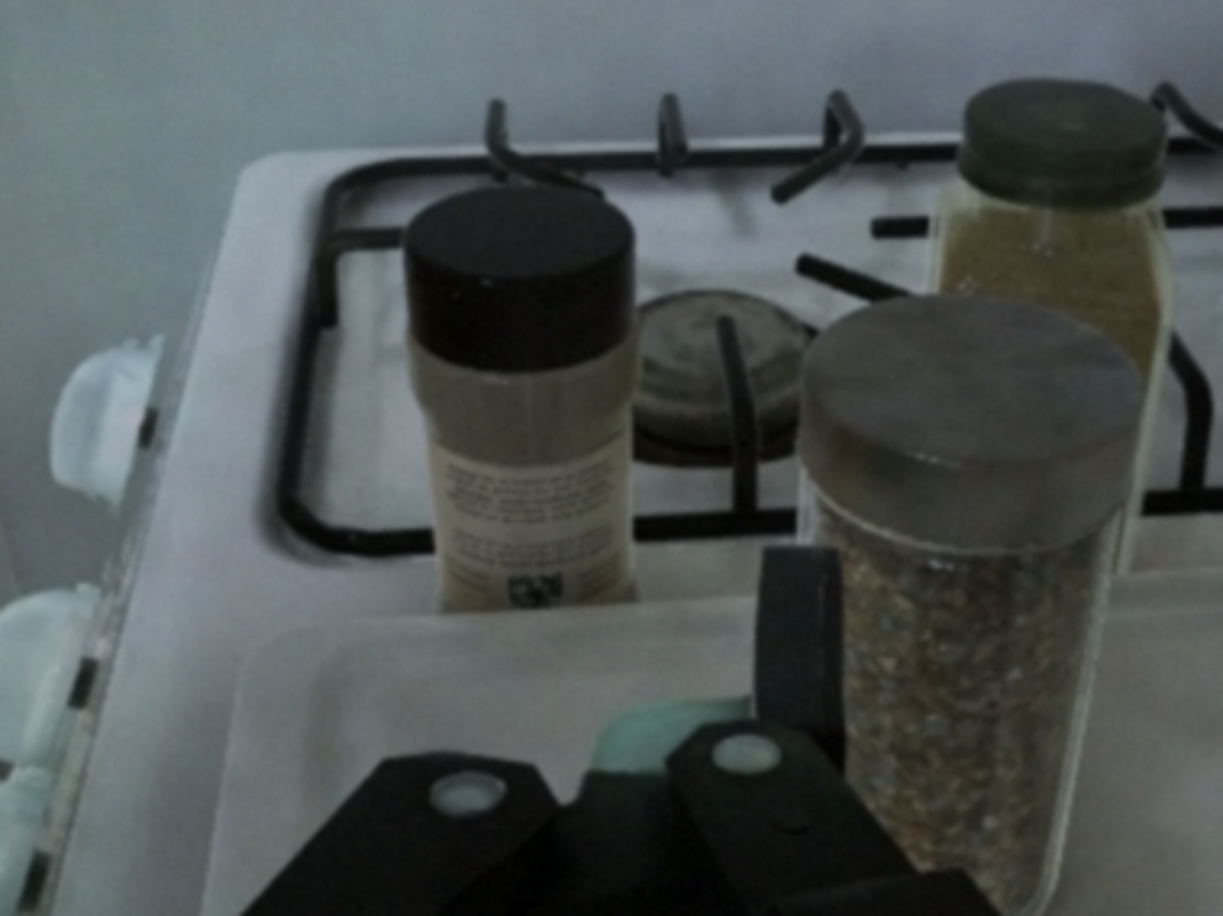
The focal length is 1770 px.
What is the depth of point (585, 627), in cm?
33.3
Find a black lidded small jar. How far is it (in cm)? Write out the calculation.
Location: (508, 440)
Edge pixels: (429, 467), (631, 462)
Apparent size = √((631 − 429)² + (467 − 462)²) = 202 px
Real size ≈ 4.0 cm
Distance = focal length × real size / apparent size = 1770 × 4.0 / 202 = 35.0 cm
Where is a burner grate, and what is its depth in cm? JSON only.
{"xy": [327, 224], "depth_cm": 56.3}
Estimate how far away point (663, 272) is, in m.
0.60
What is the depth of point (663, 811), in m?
0.12
